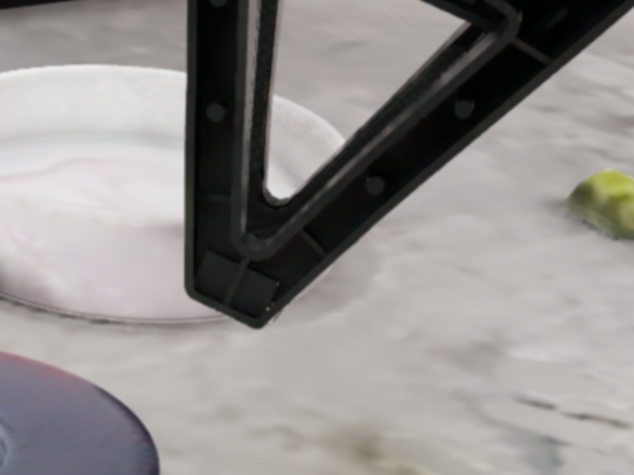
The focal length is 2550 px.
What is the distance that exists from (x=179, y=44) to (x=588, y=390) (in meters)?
0.248

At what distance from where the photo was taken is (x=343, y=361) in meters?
0.580

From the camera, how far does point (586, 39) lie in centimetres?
35.0

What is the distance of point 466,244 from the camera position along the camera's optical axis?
0.654m

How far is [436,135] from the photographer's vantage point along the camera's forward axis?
37.4 cm

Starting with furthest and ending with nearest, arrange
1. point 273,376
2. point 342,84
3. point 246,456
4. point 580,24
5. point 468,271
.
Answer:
point 342,84
point 468,271
point 273,376
point 246,456
point 580,24

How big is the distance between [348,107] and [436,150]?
37.3 centimetres

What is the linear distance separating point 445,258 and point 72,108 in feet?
0.351

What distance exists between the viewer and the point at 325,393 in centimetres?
56.3

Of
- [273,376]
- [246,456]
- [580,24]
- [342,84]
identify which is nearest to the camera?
[580,24]

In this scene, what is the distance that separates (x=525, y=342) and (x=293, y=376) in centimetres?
6.3

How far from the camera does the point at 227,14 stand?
14.67 inches

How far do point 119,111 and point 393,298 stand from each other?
4.01 inches

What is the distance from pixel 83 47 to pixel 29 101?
114 mm

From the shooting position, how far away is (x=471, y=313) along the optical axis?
61.3cm

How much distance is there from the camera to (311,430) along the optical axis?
1.788 feet

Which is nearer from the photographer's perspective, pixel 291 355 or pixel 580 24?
pixel 580 24

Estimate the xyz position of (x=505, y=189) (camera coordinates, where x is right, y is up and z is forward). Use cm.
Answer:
(5.1, 1.3, 69.5)

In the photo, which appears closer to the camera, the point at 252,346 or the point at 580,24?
the point at 580,24

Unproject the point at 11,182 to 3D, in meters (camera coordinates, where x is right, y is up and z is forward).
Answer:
(-0.077, 0.014, 0.638)

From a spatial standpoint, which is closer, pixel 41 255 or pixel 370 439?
pixel 370 439

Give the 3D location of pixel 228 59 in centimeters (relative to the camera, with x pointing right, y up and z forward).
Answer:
(-1.3, 2.6, 37.5)

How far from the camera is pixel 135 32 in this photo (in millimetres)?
791
